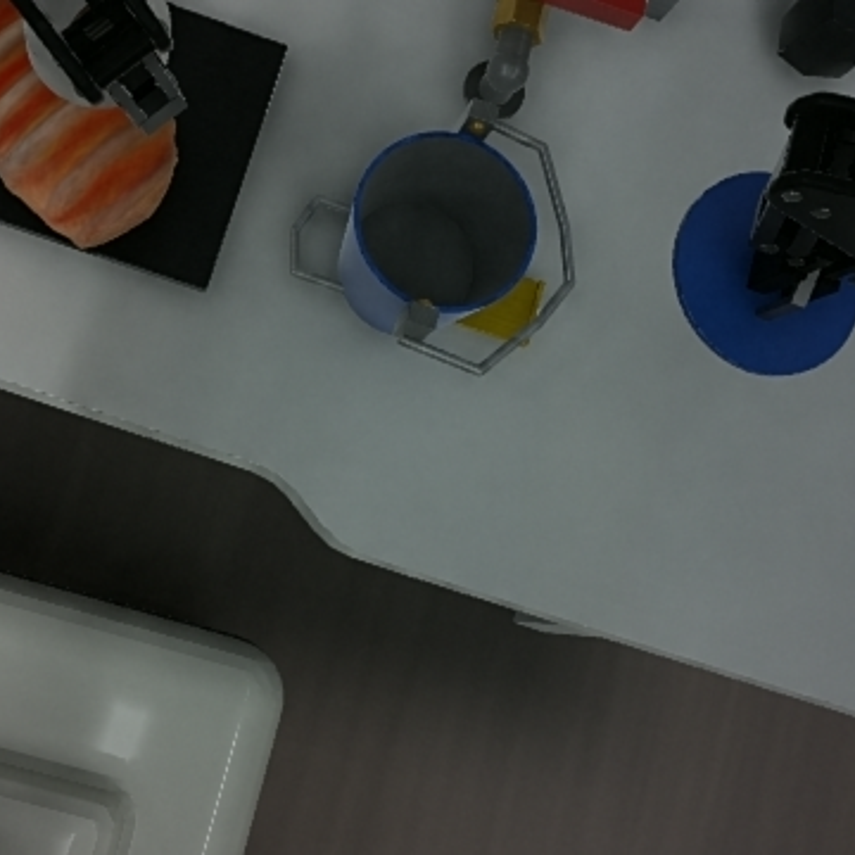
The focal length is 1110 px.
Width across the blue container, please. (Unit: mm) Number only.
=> 85
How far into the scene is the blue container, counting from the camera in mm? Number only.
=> 439
